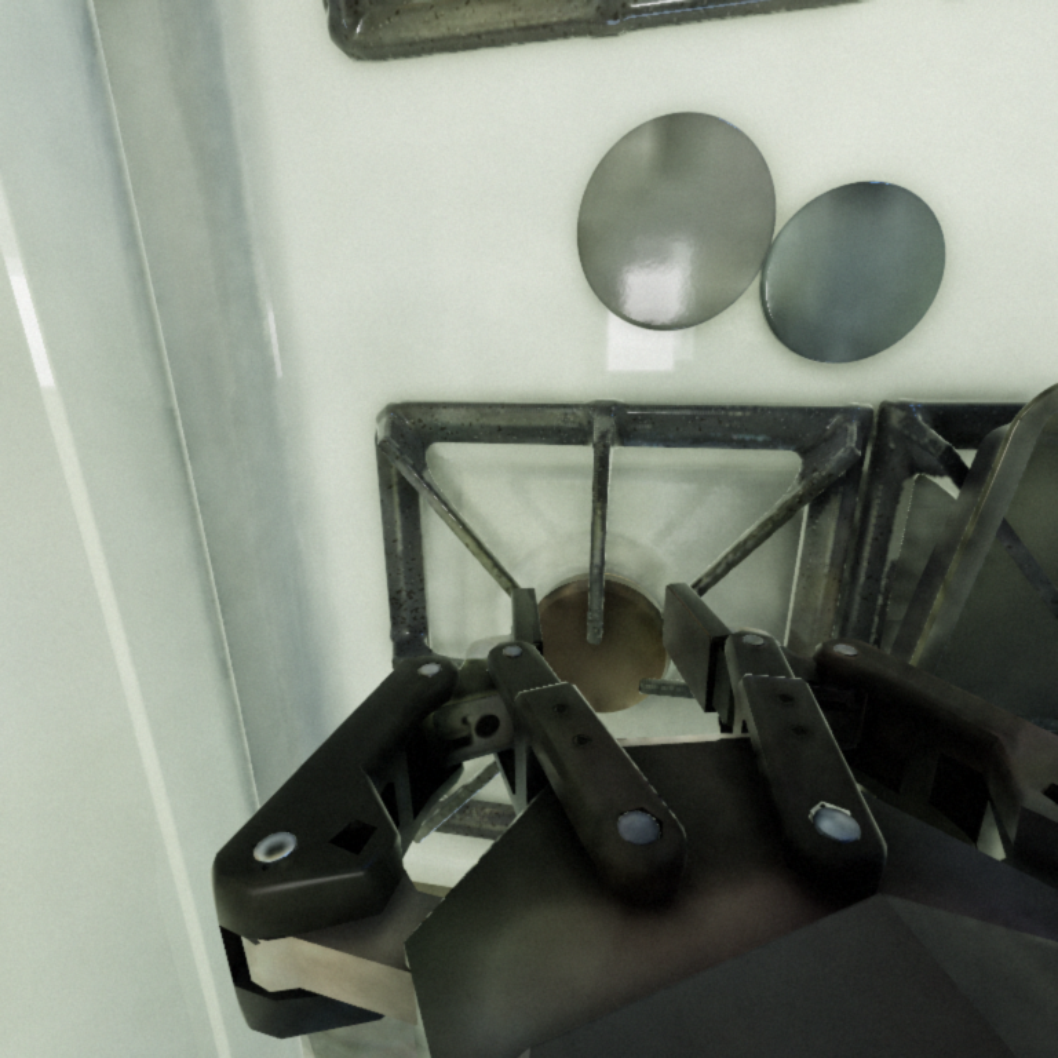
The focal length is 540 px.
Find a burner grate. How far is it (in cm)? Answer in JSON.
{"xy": [925, 448], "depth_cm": 21.2}
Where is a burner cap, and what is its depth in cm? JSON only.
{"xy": [671, 263], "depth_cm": 22.4}
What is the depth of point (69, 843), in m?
0.148
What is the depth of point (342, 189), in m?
0.245
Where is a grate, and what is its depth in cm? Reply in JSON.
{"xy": [835, 456], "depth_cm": 21.6}
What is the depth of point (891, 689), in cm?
10.7
